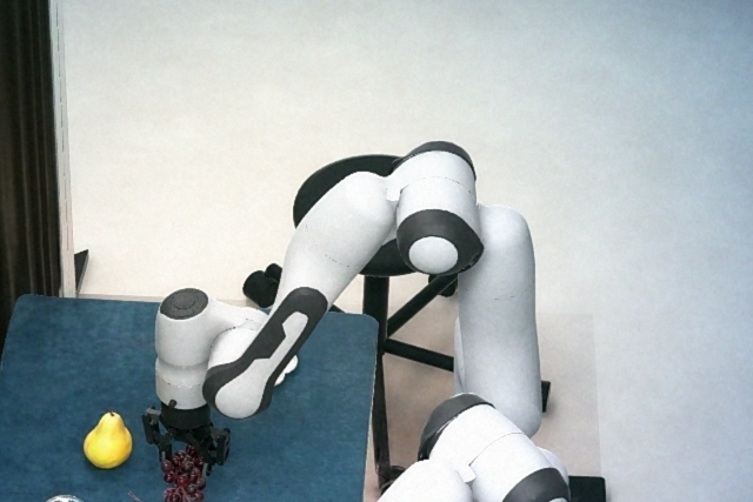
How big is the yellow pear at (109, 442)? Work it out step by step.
Physical size ≈ 7.8 cm
Endpoints: (95, 464), (123, 423)
Size in the image = √((123 − 95)² + (464 − 423)²) = 50 px
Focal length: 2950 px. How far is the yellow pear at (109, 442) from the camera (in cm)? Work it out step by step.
Distance = focal length × physical size / size in the image = 2950 × 7.8 / 50 = 460.2 cm
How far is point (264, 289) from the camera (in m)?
5.972
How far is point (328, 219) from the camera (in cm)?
408.9
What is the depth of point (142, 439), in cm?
467.2
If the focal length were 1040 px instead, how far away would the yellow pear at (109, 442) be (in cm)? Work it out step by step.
Distance = focal length × physical size / size in the image = 1040 × 7.8 / 50 = 162.2 cm
